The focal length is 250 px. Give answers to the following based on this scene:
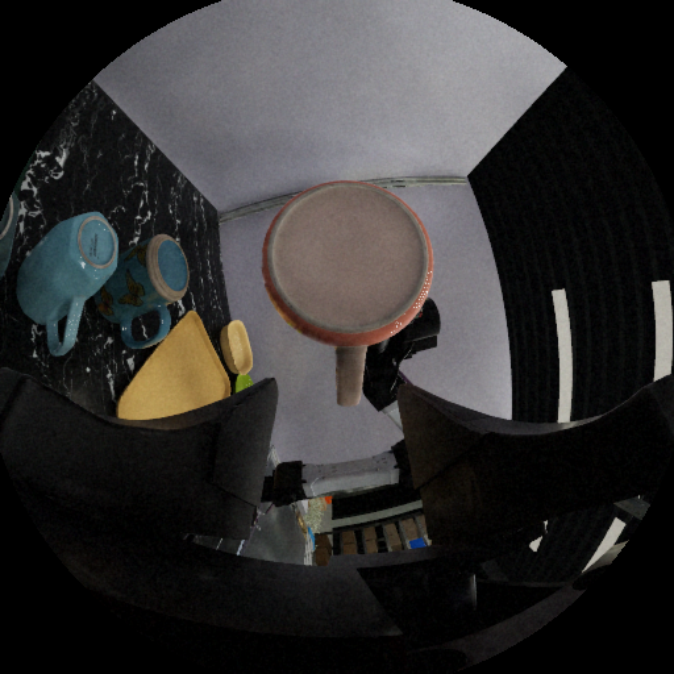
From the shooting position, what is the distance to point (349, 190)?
101 millimetres

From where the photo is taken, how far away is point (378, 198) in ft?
0.331

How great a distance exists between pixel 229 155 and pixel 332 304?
65.5 cm

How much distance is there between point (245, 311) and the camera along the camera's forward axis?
30.80 inches

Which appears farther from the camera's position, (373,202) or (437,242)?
(437,242)

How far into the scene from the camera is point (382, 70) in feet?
0.911

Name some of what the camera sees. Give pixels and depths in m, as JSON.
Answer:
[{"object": "light blue mug", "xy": [80, 266], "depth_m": 0.104}, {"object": "yellow dish", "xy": [236, 357], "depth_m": 0.651}, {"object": "pink mug", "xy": [362, 253], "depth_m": 0.102}]

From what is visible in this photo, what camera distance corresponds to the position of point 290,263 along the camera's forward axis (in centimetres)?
10.2

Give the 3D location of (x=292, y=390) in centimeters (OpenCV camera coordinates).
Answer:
(-14.7, 17.8, 79.6)

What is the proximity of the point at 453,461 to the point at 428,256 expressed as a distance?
0.084m

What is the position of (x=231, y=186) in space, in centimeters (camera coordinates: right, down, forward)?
(-33.1, -47.0, 61.5)

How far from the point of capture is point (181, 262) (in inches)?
10.21

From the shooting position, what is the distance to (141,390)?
0.262 meters

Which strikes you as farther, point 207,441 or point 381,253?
point 381,253

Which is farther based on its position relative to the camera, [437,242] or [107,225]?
[437,242]

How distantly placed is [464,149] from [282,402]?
3.512 ft

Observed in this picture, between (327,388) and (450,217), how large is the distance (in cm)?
76.9

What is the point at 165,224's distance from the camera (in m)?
0.370
